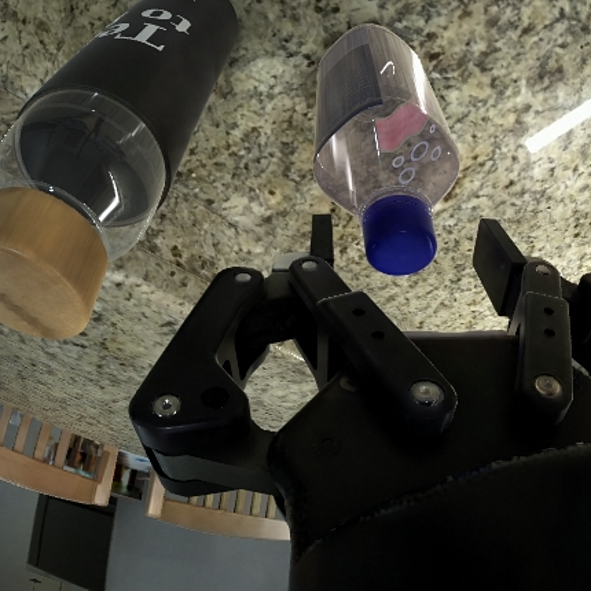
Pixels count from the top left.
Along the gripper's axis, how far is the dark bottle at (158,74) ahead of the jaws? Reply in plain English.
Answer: 1.5 centimetres forward.
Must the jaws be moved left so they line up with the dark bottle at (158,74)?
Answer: yes
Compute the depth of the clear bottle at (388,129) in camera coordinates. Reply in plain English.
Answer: Roughly 17.4 centimetres from the viewpoint.
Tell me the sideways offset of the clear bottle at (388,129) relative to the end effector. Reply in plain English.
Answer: 0.4 centimetres left.
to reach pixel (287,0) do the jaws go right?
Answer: no
